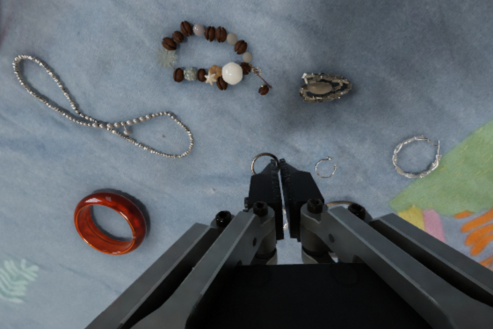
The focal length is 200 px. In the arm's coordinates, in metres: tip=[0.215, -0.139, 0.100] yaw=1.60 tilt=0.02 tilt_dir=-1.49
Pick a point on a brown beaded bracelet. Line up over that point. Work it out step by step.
Brown beaded bracelet: pixel (169, 48)
Spot straight below the gripper: (274, 144)
Error right in the picture ≈ -0.084 m
Error up in the picture ≈ 0.091 m
Picture right, in the arm's axes = (cos(yaw), sin(yaw)) = (cos(1.60), sin(1.60)) = (-0.029, 1.000)
Picture up, in the arm's axes = (-sin(yaw), cos(yaw)) = (-1.000, -0.029)
Move = error right × picture right + error up × picture up = -0.084 × (-0.029, 1.000) + 0.091 × (-1.000, -0.029) = (-0.089, -0.087) m
Goal = tip + move = (0.215, -0.139) + (-0.089, -0.087) = (0.126, -0.226) m
Distance to move = √((-0.089)² + (-0.087)²) = 0.124 m
Lined up before the move (within 0.02 m)? 0.124 ≥ 0.02, so no
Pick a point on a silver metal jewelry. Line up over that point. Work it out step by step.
Silver metal jewelry: pixel (314, 87)
Spot straight below the gripper: (274, 144)
Error right in the picture ≈ 0.035 m
Error up in the picture ≈ 0.050 m
Picture right, in the arm's axes = (cos(yaw), sin(yaw)) = (cos(1.60), sin(1.60)) = (-0.029, 1.000)
Picture up, in the arm's axes = (-sin(yaw), cos(yaw)) = (-1.000, -0.029)
Move = error right × picture right + error up × picture up = 0.035 × (-0.029, 1.000) + 0.050 × (-1.000, -0.029) = (-0.051, 0.034) m
Goal = tip + move = (0.215, -0.139) + (-0.051, 0.034) = (0.164, -0.105) m
Distance to move = √((-0.051)² + 0.034²) = 0.061 m
Lined up before the move (within 0.02 m)? 0.061 ≥ 0.02, so no
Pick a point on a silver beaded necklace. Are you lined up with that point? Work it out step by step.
Silver beaded necklace: pixel (96, 126)
Spot straight below the gripper: (274, 144)
Error right in the picture ≈ -0.164 m
Error up in the picture ≈ 0.031 m
Picture right, in the arm's axes = (cos(yaw), sin(yaw)) = (cos(1.60), sin(1.60)) = (-0.029, 1.000)
Picture up, in the arm's axes = (-sin(yaw), cos(yaw)) = (-1.000, -0.029)
Move = error right × picture right + error up × picture up = -0.164 × (-0.029, 1.000) + 0.031 × (-1.000, -0.029) = (-0.026, -0.165) m
Goal = tip + move = (0.215, -0.139) + (-0.026, -0.165) = (0.189, -0.304) m
Distance to move = √((-0.026)² + (-0.165)²) = 0.167 m
Lined up (within 0.02 m)? 0.167 ≥ 0.02, so no
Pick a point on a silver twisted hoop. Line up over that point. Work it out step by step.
Silver twisted hoop: pixel (407, 141)
Spot straight below the gripper: (274, 144)
Error right in the picture ≈ 0.119 m
Error up in the picture ≈ -0.003 m
Picture right, in the arm's axes = (cos(yaw), sin(yaw)) = (cos(1.60), sin(1.60)) = (-0.029, 1.000)
Picture up, in the arm's axes = (-sin(yaw), cos(yaw)) = (-1.000, -0.029)
Move = error right × picture right + error up × picture up = 0.119 × (-0.029, 1.000) + (-0.003) × (-1.000, -0.029) = (0.000, 0.119) m
Goal = tip + move = (0.215, -0.139) + (0.000, 0.119) = (0.215, -0.020) m
Distance to move = √(0.000² + 0.119²) = 0.119 m
Lined up before the move (within 0.02 m)? 0.119 ≥ 0.02, so no
